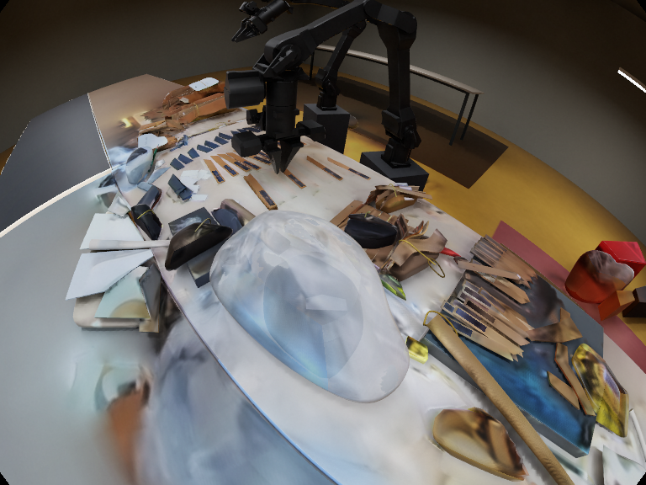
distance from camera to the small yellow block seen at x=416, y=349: 31.9 centimeters
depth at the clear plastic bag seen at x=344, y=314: 28.3 centimeters
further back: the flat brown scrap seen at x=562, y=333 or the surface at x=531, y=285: the surface at x=531, y=285
